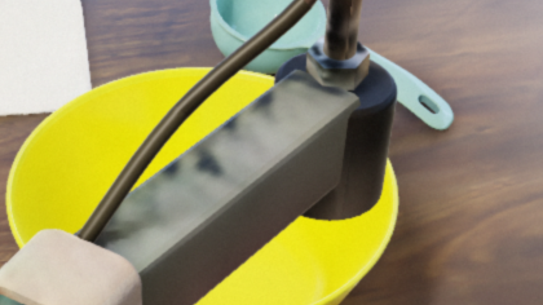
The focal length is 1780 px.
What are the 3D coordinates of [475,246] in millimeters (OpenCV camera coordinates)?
(99, 46, 870)

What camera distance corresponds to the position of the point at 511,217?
0.887 metres

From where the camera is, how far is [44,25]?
99.2 centimetres

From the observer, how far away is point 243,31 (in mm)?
985

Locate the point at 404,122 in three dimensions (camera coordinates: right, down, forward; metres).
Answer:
(0.070, -0.016, 0.941)

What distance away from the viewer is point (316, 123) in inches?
17.18

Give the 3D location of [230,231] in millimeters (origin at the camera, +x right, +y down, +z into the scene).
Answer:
(-10, 19, 416)

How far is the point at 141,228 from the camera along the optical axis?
1.314 feet

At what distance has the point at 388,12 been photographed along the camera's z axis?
101.7 cm

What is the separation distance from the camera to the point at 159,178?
0.415 metres

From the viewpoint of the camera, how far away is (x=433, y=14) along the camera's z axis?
1.016m

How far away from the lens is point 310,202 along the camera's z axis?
44.6 cm
